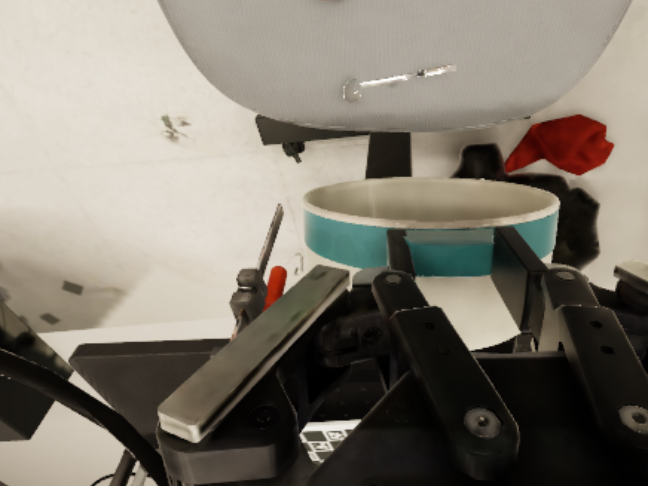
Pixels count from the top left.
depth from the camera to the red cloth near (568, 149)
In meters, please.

1.02

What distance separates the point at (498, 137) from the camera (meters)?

1.08

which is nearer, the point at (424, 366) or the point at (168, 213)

point at (424, 366)

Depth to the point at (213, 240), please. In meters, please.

1.45

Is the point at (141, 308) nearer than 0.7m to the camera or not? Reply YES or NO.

NO

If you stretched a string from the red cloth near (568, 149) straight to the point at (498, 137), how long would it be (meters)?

0.17

